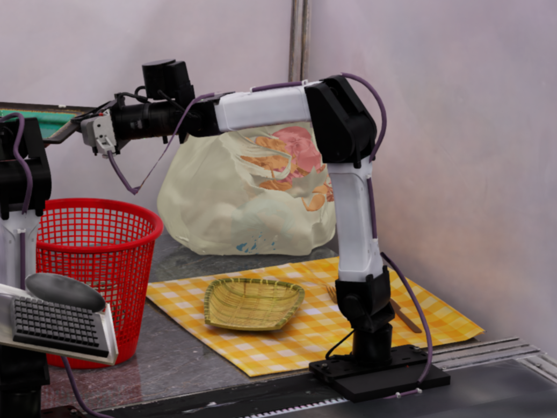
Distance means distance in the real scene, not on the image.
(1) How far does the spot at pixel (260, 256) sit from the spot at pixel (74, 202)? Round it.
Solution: 2 ft
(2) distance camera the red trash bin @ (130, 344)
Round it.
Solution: 12 ft
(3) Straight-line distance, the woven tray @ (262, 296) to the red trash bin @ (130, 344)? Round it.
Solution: 1 ft
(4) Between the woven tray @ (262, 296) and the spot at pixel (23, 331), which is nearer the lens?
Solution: the spot at pixel (23, 331)
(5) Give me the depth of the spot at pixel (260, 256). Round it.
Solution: 14 ft
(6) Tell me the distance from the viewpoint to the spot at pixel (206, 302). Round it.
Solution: 12 ft
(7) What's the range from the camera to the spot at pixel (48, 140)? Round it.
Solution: 12 ft
